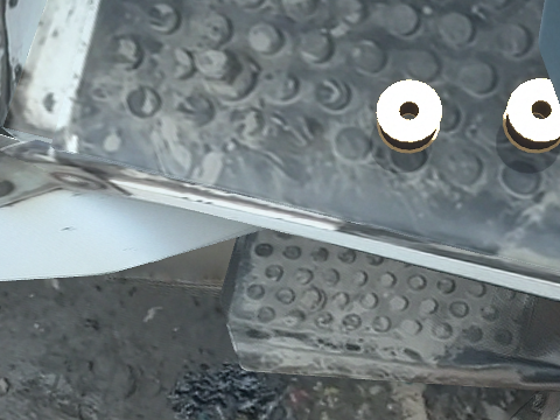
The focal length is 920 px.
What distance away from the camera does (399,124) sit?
1.203 feet

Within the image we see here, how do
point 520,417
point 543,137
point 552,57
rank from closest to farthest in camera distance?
point 552,57, point 543,137, point 520,417

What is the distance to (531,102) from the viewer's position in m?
0.362

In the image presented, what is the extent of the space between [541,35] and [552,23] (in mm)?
15

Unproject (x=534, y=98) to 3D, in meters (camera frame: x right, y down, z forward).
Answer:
(0.101, -0.044, 0.363)

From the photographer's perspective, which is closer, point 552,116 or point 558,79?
point 558,79

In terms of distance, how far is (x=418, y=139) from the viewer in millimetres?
364

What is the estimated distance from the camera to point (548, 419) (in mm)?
1223

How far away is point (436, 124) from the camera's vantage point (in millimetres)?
365

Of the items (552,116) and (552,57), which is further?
(552,116)

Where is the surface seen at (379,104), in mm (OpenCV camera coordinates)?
(40, -42, 369)

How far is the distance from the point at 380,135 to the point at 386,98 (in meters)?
0.019

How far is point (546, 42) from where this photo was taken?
7.68 inches

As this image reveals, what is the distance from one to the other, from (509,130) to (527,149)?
1.1 centimetres

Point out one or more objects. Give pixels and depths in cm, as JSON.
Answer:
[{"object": "short flanged cylinder", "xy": [396, 138], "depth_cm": 36.5}]

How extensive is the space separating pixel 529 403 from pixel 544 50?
43.52 inches

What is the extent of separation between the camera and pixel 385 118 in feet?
1.207

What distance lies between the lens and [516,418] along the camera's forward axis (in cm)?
122.8
